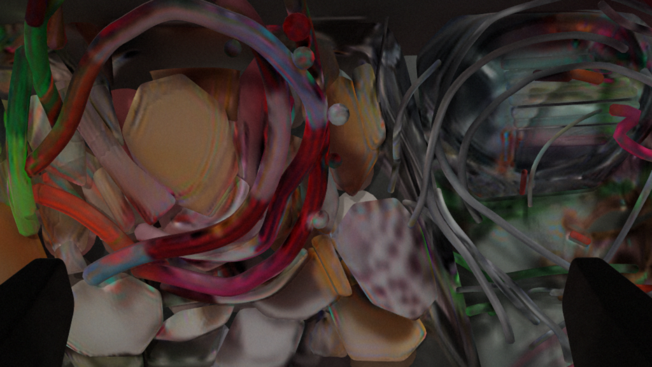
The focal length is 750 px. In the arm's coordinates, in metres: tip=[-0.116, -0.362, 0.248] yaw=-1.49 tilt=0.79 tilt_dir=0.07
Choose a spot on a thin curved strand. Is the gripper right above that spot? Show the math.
Thin curved strand: pixel (472, 200)
Going straight down, the gripper lands at: (322, 316)
Error right in the picture: about 0.061 m
Error up in the picture: about 0.045 m
Picture right, in the arm's axes = (cos(yaw), sin(yaw)) = (cos(-1.49), sin(-1.49)) = (0.081, -0.997)
Picture up, in the arm's axes = (-sin(yaw), cos(yaw)) = (0.997, 0.081)
Move = error right * picture right + error up * picture up = 0.061 * (0.081, -0.997) + 0.045 * (0.997, 0.081) = (0.050, -0.057) m
Target = tip + move = (-0.116, -0.362) + (0.050, -0.057) = (-0.066, -0.419) m
Length of the move = sqrt(0.050^2 + (-0.057)^2) = 0.076 m
Lined up (within 0.02 m)? 0.076 >= 0.02, so no
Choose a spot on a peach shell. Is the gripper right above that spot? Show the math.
Peach shell: pixel (168, 141)
Going straight down, the gripper lands at: (322, 316)
Error right in the picture: about -0.070 m
Error up in the picture: about 0.079 m
Picture right, in the arm's axes = (cos(yaw), sin(yaw)) = (cos(-1.49), sin(-1.49)) = (0.081, -0.997)
Picture up, in the arm's axes = (-sin(yaw), cos(yaw)) = (0.997, 0.081)
Move = error right * picture right + error up * picture up = -0.070 * (0.081, -0.997) + 0.079 * (0.997, 0.081) = (0.073, 0.076) m
Target = tip + move = (-0.116, -0.362) + (0.073, 0.076) = (-0.043, -0.286) m
Length of the move = sqrt(0.073^2 + 0.076^2) = 0.105 m
Lined up (within 0.02 m)? 0.105 >= 0.02, so no
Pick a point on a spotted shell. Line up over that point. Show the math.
Spotted shell: pixel (396, 287)
Going straight down, the gripper lands at: (322, 316)
Error right in the picture: about 0.034 m
Error up in the picture: about 0.013 m
Picture right, in the arm's axes = (cos(yaw), sin(yaw)) = (cos(-1.49), sin(-1.49)) = (0.081, -0.997)
Picture up, in the arm's axes = (-sin(yaw), cos(yaw)) = (0.997, 0.081)
Move = error right * picture right + error up * picture up = 0.034 * (0.081, -0.997) + 0.013 * (0.997, 0.081) = (0.016, -0.033) m
Target = tip + move = (-0.116, -0.362) + (0.016, -0.033) = (-0.100, -0.395) m
Length of the move = sqrt(0.016^2 + (-0.033)^2) = 0.037 m
Lined up already (within 0.02 m)? 0.037 >= 0.02, so no
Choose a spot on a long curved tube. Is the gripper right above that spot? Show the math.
Long curved tube: pixel (172, 280)
Going straight down, the gripper lands at: (322, 316)
Error right in the picture: about -0.067 m
Error up in the picture: about 0.016 m
Picture right, in the arm's axes = (cos(yaw), sin(yaw)) = (cos(-1.49), sin(-1.49)) = (0.081, -0.997)
Picture up, in the arm's axes = (-sin(yaw), cos(yaw)) = (0.997, 0.081)
Move = error right * picture right + error up * picture up = -0.067 * (0.081, -0.997) + 0.016 * (0.997, 0.081) = (0.011, 0.068) m
Target = tip + move = (-0.116, -0.362) + (0.011, 0.068) = (-0.105, -0.294) m
Length of the move = sqrt(0.011^2 + 0.068^2) = 0.069 m
Lined up (within 0.02 m)? 0.069 >= 0.02, so no
